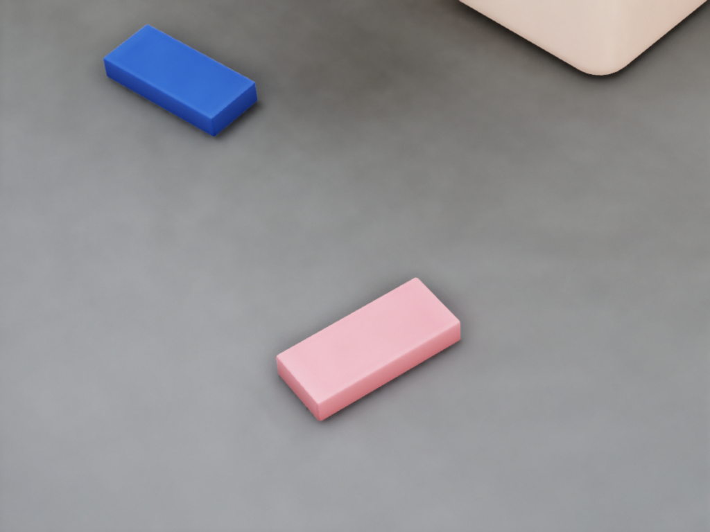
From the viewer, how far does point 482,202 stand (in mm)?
479

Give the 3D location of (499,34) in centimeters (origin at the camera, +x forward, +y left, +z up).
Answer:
(52.3, -4.2, 6.8)

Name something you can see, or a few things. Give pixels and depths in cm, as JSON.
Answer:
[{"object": "small pink block", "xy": [385, 321], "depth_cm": 44.4}, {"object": "small blue block", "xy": [197, 90], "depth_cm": 50.3}]

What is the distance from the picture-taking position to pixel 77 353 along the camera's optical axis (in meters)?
0.452

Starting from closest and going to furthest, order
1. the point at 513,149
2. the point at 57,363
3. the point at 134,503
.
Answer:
the point at 134,503 → the point at 57,363 → the point at 513,149

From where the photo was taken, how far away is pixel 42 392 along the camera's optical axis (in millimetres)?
444

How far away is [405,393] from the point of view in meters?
0.438

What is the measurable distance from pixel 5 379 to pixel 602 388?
149 millimetres

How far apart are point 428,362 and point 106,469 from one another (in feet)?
0.273

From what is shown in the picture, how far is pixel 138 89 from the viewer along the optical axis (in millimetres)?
512

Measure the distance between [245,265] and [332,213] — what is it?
2.9cm

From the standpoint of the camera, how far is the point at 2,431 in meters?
0.437

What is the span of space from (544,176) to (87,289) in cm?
12.7

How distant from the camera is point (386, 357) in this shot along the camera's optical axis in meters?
0.436

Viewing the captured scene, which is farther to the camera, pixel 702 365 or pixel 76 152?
pixel 76 152

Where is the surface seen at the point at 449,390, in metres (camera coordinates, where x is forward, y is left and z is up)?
(0.438, -0.023, -0.031)

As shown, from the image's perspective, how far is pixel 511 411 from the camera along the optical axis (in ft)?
1.420

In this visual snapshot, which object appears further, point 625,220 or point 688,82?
point 688,82
